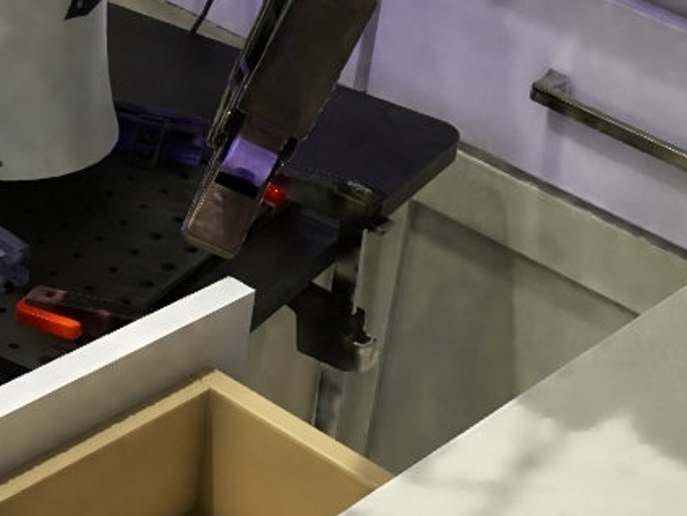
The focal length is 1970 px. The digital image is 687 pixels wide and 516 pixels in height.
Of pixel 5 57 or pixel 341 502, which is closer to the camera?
pixel 341 502

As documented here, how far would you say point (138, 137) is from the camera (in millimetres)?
1295

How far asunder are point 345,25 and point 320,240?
1.883 feet

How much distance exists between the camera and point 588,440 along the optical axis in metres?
0.766

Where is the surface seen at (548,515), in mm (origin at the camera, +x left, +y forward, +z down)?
(-75, 720, 94)

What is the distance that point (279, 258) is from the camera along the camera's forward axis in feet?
4.033

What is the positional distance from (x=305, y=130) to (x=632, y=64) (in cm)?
72.5

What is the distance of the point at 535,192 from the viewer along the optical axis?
147.6 centimetres

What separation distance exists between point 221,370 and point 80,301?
0.150 metres

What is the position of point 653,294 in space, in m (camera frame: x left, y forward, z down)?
(-0.227, 1.438, 0.027)

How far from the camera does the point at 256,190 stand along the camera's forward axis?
2.383ft

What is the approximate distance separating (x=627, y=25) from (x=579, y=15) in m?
0.040

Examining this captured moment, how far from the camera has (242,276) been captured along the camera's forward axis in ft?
3.954

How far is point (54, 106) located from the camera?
1.171 meters

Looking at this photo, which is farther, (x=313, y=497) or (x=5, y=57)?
(x=5, y=57)

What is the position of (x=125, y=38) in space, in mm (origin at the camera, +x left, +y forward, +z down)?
(162, 1473, -164)

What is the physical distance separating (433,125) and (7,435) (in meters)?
0.616

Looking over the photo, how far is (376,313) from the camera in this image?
1621 millimetres

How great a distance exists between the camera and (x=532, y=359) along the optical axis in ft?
5.060

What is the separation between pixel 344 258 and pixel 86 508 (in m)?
0.385
